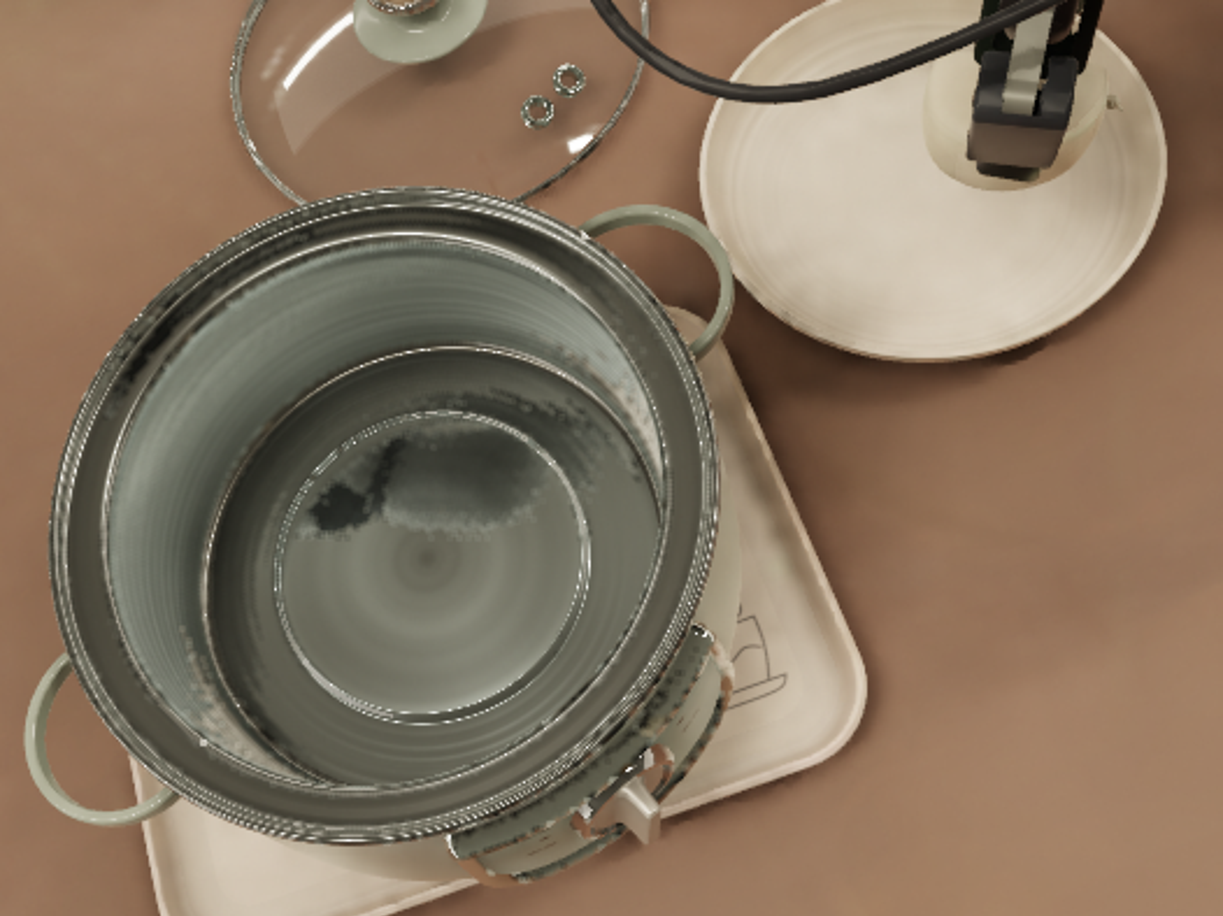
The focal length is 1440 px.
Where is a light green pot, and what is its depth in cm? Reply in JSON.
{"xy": [501, 628], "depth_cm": 56.7}
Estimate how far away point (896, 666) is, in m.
0.59
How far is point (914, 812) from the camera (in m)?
0.56
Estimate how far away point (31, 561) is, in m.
0.69
